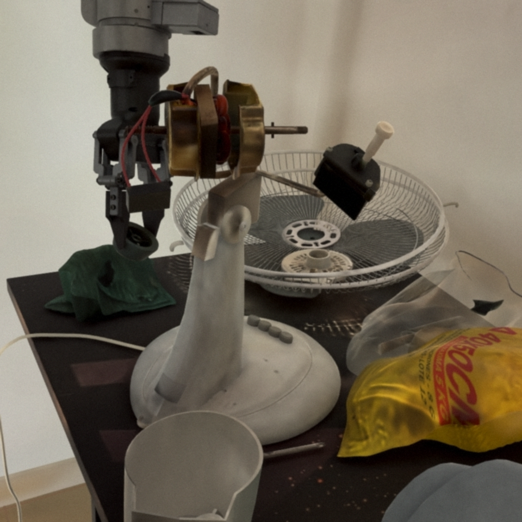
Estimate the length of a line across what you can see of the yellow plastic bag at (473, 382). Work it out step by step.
Physical span ≈ 14.0 cm
Edges: (471, 327), (476, 451)
Apparent span = √((476 − 471)² + (451 − 327)²) = 124 px
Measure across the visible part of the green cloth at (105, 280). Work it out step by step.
Physical span ≈ 9.0 cm
Edges: (99, 246), (112, 313)
Apparent span = √((112 − 99)² + (313 − 246)²) = 68 px
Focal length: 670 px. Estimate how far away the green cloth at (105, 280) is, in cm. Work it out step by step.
Depth = focal length × physical span / apparent span = 670 × 9.0 / 68 = 88.7 cm
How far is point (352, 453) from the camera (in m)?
0.68
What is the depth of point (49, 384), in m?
0.74
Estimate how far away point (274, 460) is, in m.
0.67
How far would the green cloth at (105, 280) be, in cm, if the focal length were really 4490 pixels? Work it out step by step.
Depth = focal length × physical span / apparent span = 4490 × 9.0 / 68 = 594.3 cm
